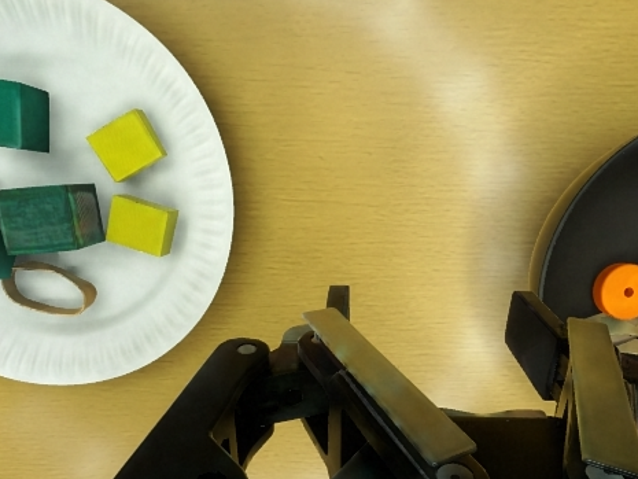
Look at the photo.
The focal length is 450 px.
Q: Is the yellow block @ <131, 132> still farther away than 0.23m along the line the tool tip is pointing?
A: No.
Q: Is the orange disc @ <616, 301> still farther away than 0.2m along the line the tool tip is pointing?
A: No.
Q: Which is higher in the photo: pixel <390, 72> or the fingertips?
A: In the photo, pixel <390, 72> appears higher than the fingertips.
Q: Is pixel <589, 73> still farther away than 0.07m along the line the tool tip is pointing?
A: Yes.
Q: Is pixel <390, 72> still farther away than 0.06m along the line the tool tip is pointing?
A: Yes.
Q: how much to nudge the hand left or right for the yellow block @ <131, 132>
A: It comes to 15.1cm left.
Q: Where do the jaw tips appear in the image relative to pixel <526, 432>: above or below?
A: In the image, the jaw tips are above pixel <526, 432>.
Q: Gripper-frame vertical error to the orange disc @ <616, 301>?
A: The gripper should go 4.1cm down.
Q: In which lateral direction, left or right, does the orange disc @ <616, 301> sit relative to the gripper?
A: Confirmed: right.
